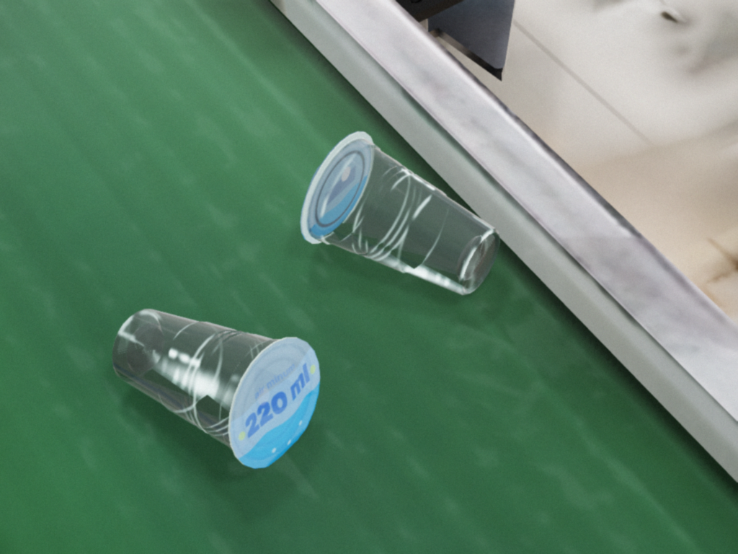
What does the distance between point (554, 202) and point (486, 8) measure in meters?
0.99

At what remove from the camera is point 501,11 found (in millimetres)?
1970

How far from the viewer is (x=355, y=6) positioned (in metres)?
1.15

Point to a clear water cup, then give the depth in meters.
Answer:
(206, 373), 0.925 meters

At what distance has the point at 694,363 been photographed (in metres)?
0.93

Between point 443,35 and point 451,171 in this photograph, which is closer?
point 451,171

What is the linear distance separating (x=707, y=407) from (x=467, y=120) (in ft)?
0.74

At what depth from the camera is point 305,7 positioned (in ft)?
3.84

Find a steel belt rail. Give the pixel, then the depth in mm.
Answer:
(671, 334), 941 mm

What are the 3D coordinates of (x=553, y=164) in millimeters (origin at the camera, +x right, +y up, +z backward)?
(94, 57, -1035)

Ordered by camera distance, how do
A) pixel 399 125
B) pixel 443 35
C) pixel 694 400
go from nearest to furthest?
pixel 694 400
pixel 399 125
pixel 443 35

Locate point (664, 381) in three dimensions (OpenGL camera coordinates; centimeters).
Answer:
(13.7, -4.9, -94.7)

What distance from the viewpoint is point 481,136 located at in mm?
1055

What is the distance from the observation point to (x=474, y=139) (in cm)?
105.4

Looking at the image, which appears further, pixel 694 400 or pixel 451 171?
pixel 451 171

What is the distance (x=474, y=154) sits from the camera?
1.04 metres

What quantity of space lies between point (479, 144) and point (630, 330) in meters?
0.15

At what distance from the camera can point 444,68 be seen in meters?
1.10

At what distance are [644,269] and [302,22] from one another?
0.30 m
